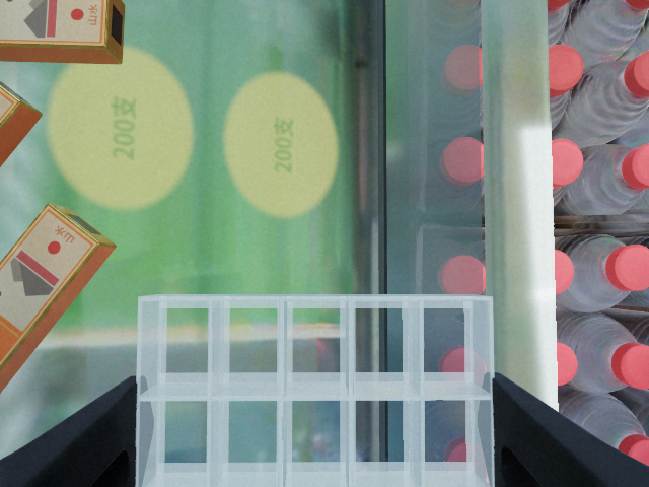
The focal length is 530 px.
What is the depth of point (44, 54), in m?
0.143
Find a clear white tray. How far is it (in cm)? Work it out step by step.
Pixel: (152, 319)
Opposite edges: (136, 390), (492, 390)
Apparent size = 492 - 136 = 356 px
True size ≈ 7.3 cm
Distance = focal length · true size / apparent size = 530 · 7.3 / 356 = 10.9 cm
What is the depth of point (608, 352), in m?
0.390
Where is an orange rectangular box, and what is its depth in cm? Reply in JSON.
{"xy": [52, 245], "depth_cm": 13.5}
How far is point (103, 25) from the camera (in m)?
0.138
